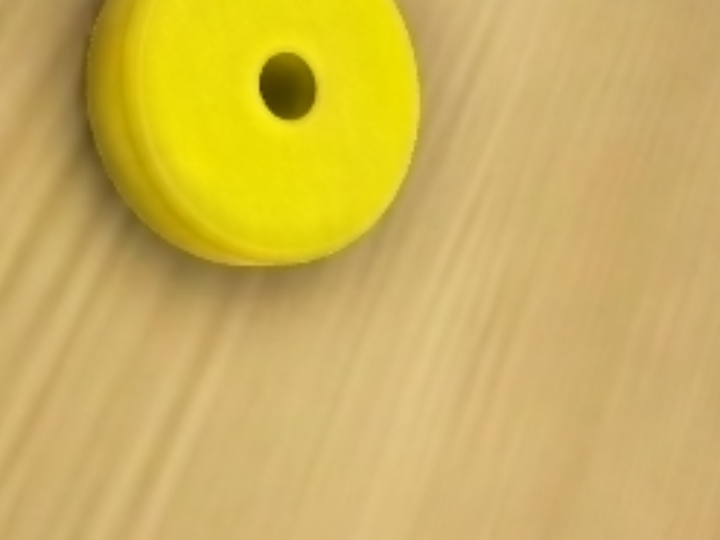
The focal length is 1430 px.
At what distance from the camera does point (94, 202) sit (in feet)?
0.487

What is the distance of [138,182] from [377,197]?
1.08 inches

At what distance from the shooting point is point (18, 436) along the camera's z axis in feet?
0.470

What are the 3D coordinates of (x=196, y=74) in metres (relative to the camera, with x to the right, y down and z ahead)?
(-0.016, -0.020, 0.143)

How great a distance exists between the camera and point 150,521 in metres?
0.152

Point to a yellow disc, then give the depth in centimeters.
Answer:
(220,135), 14.5 centimeters

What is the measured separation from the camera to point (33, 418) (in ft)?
0.473

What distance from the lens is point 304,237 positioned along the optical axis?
15.1cm

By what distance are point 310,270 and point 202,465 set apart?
0.026 m

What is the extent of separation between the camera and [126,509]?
15.0cm

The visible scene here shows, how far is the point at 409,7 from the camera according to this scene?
174 millimetres

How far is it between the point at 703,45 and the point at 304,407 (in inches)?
3.42

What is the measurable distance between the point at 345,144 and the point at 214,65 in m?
0.018

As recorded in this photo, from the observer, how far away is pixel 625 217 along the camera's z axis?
19.7 cm

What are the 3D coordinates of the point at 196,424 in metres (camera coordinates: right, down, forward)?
(-0.018, 0.017, 0.155)
